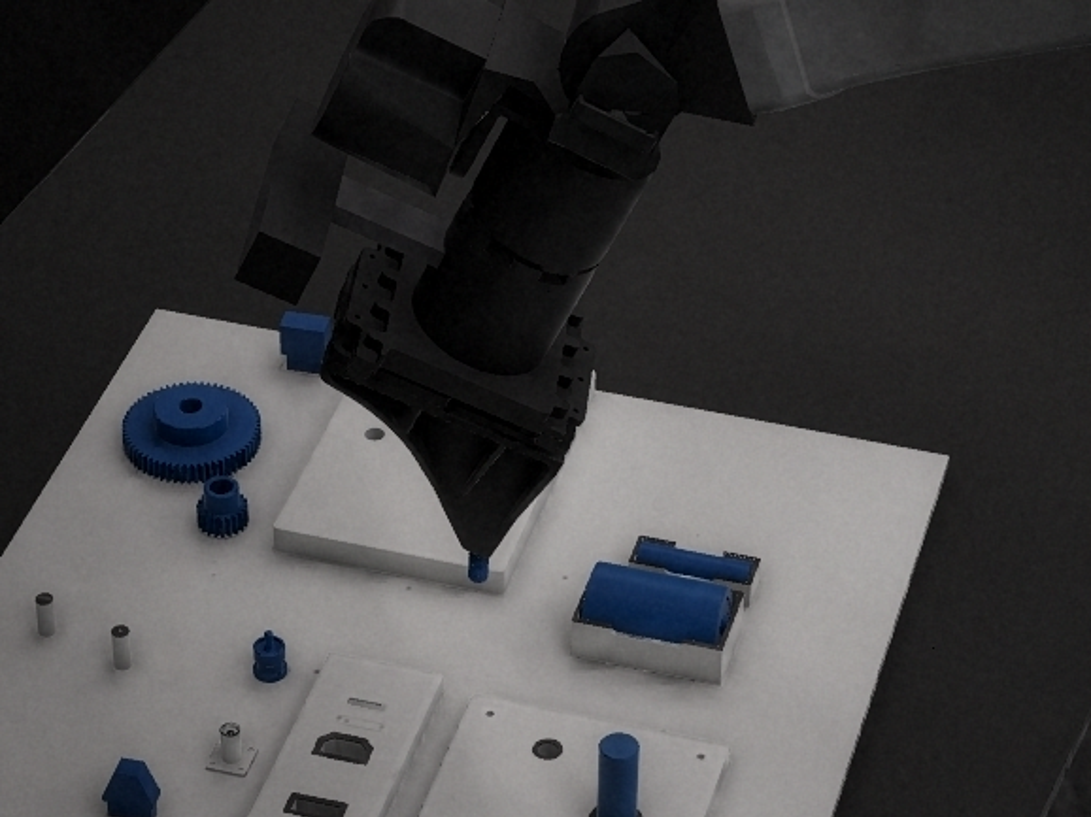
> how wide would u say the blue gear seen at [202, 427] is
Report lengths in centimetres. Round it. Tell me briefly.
Approximately 6cm.
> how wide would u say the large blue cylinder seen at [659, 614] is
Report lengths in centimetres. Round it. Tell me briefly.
Approximately 3cm.
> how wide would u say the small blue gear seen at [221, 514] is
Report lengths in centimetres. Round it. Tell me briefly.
Approximately 2cm.
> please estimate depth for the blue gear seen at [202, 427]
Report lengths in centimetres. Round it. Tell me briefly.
Roughly 168cm.
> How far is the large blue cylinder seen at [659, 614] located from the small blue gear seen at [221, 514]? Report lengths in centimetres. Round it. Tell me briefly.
Approximately 21cm.
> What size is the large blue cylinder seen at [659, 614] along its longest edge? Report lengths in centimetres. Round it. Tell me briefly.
I'd put the large blue cylinder seen at [659, 614] at 6cm.
